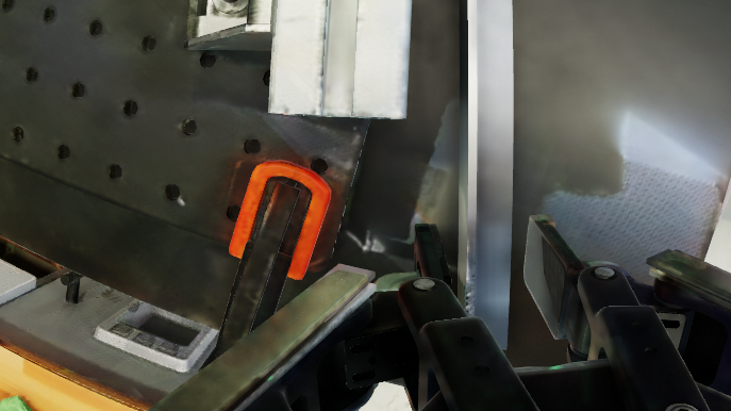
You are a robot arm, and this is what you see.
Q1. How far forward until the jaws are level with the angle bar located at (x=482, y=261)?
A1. Approx. 0.030 m.

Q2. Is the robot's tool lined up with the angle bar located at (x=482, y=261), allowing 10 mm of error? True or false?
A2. False.

